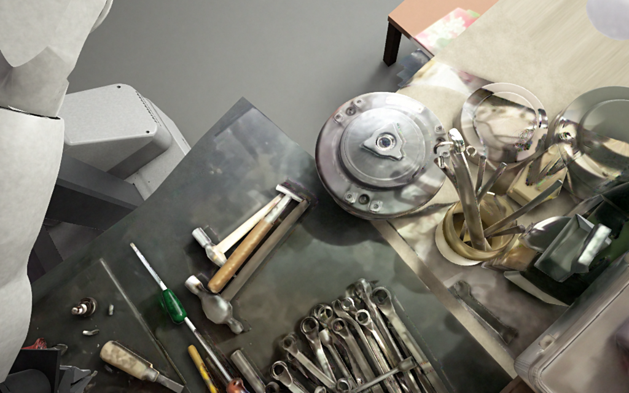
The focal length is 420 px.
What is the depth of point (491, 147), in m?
0.70
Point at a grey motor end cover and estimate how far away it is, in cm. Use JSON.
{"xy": [376, 147], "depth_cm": 61.1}
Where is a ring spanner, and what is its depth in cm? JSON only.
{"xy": [372, 307], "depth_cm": 65.0}
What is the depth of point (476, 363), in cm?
64.3
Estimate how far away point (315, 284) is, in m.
0.69
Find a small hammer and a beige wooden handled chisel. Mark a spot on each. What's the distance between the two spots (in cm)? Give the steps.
Small hammer: pixel (236, 260), depth: about 66.9 cm
Beige wooden handled chisel: pixel (122, 357), depth: about 65.8 cm
Gap across the image: about 23.2 cm
Depth gap = 66.9 - 65.8 = 1.1 cm
Straight-line distance = sqrt(gap across the image^2 + depth gap^2) = sqrt(23.2^2 + 1.1^2) = 23.2 cm
